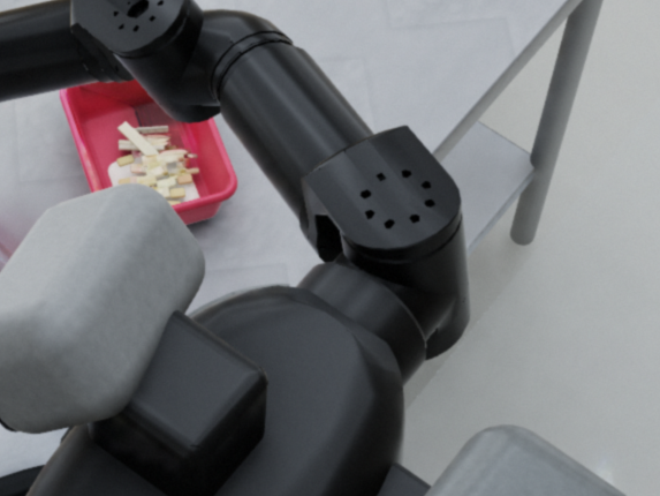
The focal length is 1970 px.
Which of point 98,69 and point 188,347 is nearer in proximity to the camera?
point 188,347

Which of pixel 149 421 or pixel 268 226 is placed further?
pixel 268 226

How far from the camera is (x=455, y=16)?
2115mm

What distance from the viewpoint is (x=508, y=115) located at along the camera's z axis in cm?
307.8

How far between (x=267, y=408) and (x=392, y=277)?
14.1 centimetres

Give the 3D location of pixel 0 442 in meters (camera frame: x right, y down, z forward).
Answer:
(-0.303, 0.178, 1.821)

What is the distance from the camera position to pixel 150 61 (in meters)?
1.532

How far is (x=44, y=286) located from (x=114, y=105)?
0.863 m

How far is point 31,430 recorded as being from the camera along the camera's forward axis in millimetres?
1206

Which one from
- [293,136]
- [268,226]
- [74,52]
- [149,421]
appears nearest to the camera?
[149,421]

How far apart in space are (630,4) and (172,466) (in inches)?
85.55

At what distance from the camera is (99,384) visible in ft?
3.810

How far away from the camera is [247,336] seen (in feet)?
4.273

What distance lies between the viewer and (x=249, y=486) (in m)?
1.247

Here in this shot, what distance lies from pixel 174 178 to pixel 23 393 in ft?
2.572

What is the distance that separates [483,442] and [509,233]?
6.125 ft

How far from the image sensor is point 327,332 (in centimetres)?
130.7

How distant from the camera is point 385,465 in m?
1.291

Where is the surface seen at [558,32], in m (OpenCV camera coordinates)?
(0.370, -0.348, 3.171)

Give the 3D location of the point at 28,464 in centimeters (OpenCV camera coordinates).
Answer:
(-27.6, 19.7, 181.2)

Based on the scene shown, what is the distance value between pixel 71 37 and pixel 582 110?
160.6 centimetres

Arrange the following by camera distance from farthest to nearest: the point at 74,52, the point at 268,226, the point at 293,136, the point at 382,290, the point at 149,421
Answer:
the point at 268,226 > the point at 74,52 > the point at 293,136 > the point at 382,290 > the point at 149,421

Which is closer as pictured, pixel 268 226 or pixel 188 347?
pixel 188 347
